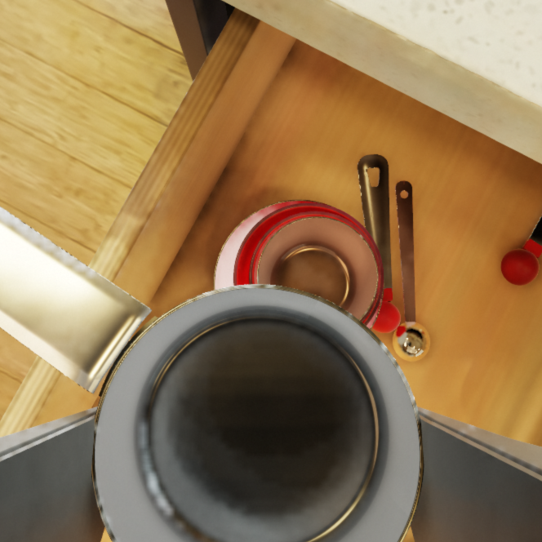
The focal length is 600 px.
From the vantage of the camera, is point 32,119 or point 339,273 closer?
point 339,273

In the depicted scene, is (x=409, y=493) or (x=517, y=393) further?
(x=517, y=393)

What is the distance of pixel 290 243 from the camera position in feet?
1.017

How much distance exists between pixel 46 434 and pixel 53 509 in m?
0.011

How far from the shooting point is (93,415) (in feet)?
0.335

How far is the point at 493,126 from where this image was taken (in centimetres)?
21.7

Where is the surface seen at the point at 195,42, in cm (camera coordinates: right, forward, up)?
(-4.2, 33.0, 12.6)

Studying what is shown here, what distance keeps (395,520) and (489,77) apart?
14.6cm

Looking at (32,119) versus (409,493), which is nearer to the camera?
(409,493)

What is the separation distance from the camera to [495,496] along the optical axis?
0.071m

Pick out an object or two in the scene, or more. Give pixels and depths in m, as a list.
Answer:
- small measuring spoon [409, 333]: 0.325 m
- metal measuring cup [325, 486]: 0.126 m

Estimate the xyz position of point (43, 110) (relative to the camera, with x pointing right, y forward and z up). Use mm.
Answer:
(-436, 1149, 308)

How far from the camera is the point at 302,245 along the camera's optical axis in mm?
316

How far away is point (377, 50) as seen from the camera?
0.209 m

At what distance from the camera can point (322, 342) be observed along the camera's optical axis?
13.0 cm

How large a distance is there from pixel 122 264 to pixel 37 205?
958 mm

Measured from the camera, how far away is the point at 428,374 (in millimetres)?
331

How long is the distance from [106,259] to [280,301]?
0.154 m
